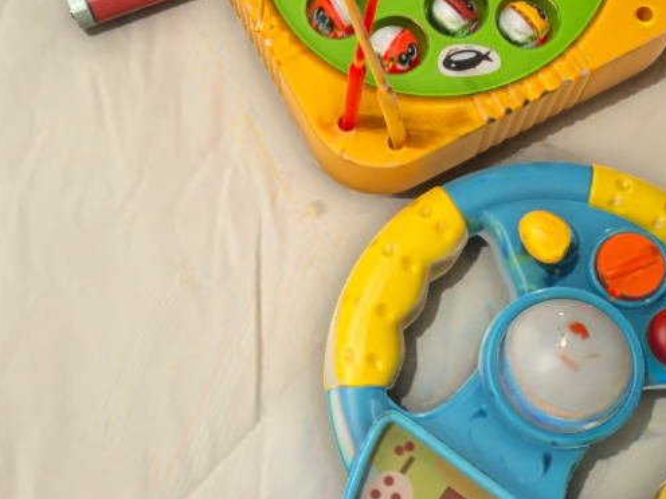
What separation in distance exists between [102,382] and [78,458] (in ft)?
0.09

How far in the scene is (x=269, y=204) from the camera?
35.5 centimetres

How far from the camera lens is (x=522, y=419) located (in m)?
0.30

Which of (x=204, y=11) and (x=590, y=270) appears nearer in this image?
(x=590, y=270)

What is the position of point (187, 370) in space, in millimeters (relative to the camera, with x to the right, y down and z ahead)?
(-54, 45, 341)

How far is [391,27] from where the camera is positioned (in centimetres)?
34.0

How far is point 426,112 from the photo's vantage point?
33.0 cm

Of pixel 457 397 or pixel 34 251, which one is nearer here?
pixel 457 397

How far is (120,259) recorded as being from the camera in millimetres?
351

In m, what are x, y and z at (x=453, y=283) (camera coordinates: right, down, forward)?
(0.046, 0.013, 0.346)

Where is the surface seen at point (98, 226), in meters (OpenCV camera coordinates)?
(-0.091, -0.009, 0.355)

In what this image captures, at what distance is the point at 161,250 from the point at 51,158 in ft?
0.19

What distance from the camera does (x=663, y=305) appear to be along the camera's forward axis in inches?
12.52

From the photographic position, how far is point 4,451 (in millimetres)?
335

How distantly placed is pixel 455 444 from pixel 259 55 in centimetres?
17.2

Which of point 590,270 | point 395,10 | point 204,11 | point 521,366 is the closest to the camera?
point 521,366

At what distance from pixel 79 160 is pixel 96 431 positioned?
0.11 meters

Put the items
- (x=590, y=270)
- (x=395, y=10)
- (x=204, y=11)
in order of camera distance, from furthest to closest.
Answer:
1. (x=204, y=11)
2. (x=395, y=10)
3. (x=590, y=270)

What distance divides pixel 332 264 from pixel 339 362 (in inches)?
1.83

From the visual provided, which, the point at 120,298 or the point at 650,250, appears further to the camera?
the point at 120,298

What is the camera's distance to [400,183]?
34.4 cm

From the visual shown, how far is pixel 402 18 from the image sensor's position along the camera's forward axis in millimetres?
342

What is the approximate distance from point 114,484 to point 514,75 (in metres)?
0.21
